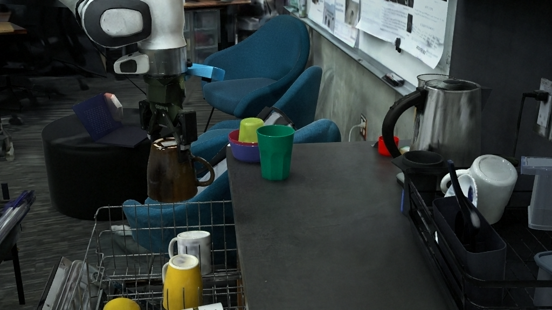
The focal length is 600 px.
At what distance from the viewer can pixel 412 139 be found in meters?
1.283

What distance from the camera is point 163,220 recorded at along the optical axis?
6.145 feet

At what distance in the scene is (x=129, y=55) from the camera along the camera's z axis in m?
1.083

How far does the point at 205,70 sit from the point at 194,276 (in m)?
0.446

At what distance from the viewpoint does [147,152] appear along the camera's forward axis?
304.9 cm

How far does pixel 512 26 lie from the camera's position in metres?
1.280

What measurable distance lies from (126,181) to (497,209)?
230.8 centimetres

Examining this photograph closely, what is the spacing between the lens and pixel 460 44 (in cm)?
153.6

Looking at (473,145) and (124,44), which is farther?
(473,145)

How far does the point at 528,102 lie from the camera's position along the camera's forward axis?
123.1 centimetres

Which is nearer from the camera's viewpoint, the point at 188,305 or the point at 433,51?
the point at 188,305

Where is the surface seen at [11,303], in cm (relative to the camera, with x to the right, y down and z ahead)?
(-105.9, 59.5, 238.6)

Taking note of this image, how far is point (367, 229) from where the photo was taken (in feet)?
3.739

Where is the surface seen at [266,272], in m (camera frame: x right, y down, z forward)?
(-0.016, 0.195, 0.991)

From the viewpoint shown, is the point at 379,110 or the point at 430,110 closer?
the point at 430,110

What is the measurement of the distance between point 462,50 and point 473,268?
0.896 meters

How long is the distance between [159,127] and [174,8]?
24.4 centimetres

